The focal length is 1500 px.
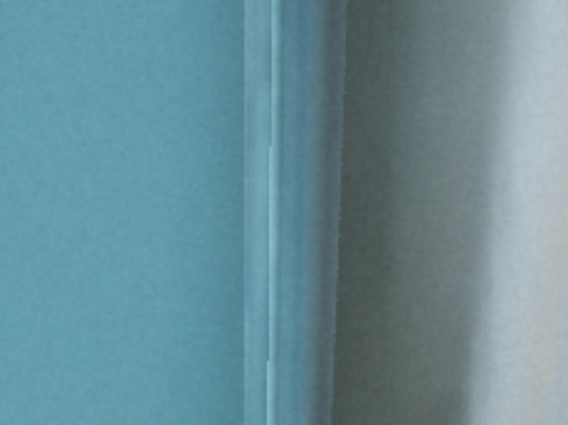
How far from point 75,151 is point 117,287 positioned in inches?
0.51

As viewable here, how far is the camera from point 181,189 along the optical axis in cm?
12.6

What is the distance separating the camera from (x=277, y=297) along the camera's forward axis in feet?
0.346

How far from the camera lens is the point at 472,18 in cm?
12.6

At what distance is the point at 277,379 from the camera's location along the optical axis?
109mm

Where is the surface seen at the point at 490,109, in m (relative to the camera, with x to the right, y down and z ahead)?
(0.017, -0.009, 0.127)

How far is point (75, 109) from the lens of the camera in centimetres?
13.0

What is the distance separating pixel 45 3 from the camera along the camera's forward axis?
0.127m

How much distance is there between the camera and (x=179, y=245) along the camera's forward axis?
129mm

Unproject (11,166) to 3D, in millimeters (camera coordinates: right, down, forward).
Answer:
(-25, -4, 136)

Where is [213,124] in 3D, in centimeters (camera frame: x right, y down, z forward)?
(-0.6, -0.7, 12.2)

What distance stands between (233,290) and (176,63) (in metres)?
0.020

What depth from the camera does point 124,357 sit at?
13.7 cm

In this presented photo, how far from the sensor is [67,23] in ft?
0.416
